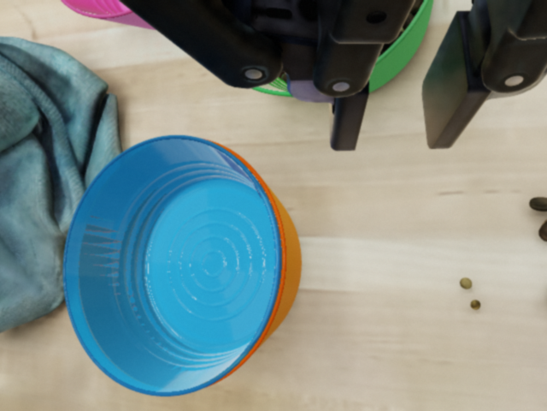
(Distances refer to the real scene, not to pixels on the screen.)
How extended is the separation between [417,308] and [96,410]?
20.1 cm

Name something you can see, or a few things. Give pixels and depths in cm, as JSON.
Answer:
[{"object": "blue bowl", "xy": [159, 303], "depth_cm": 31.4}, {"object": "green bowl", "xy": [384, 70], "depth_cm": 25.4}]

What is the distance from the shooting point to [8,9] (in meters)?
0.41

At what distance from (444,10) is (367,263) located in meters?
0.13

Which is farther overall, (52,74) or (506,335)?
(52,74)

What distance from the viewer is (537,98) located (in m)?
0.26

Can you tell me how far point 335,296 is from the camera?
0.28 meters

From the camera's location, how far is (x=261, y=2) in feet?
0.38

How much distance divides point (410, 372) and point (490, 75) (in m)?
0.18

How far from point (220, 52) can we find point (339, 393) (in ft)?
0.69

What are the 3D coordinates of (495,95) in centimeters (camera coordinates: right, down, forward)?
(5.4, -2.7, 13.7)

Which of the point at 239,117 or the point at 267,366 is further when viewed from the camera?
the point at 239,117

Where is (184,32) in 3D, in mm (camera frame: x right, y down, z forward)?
(-16, -31, 102)

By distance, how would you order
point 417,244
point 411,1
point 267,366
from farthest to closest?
point 267,366 → point 417,244 → point 411,1

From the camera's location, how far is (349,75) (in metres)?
0.12

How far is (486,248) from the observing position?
256 millimetres

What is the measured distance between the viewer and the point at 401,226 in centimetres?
27.4

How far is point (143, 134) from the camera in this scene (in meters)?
0.35
